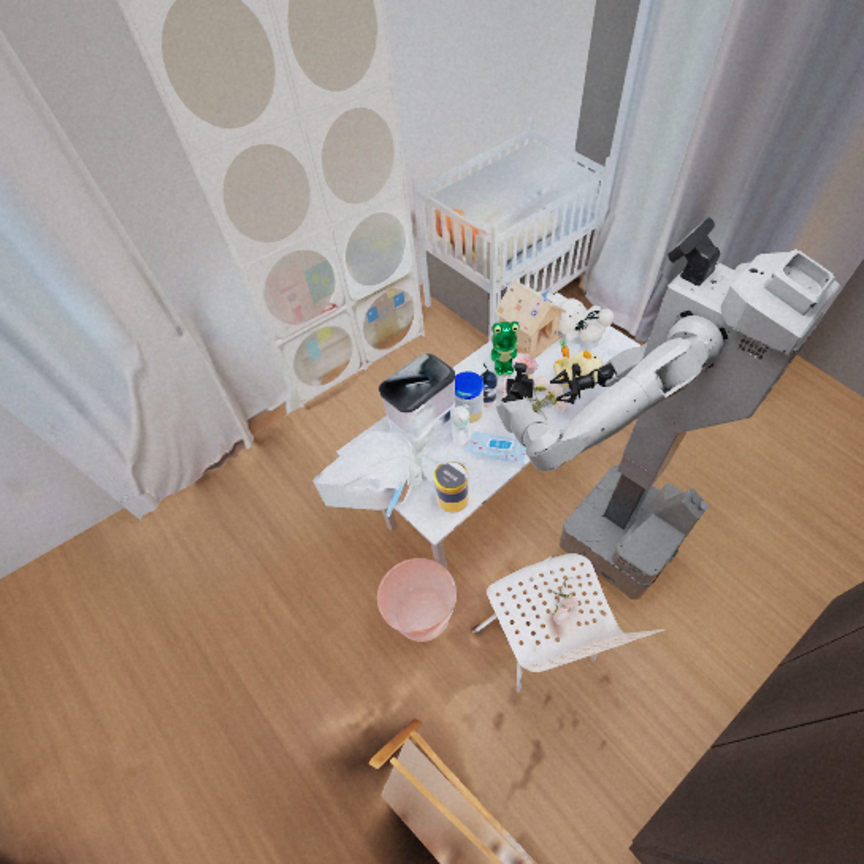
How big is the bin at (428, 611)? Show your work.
True size ≈ 35.1 cm
Edges: (400, 632), (435, 561)
Apparent size = √((435 − 400)² + (632 − 561)²) = 79 px
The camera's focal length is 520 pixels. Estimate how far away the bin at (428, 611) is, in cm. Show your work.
Depth = focal length × true size ÷ apparent size = 520 × 35.1 ÷ 79 = 231.0 cm
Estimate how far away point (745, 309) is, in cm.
130.4
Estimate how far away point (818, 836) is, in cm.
104.0
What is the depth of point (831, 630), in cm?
215.6
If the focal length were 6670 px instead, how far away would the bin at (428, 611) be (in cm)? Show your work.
Depth = focal length × true size ÷ apparent size = 6670 × 35.1 ÷ 79 = 2963.5 cm
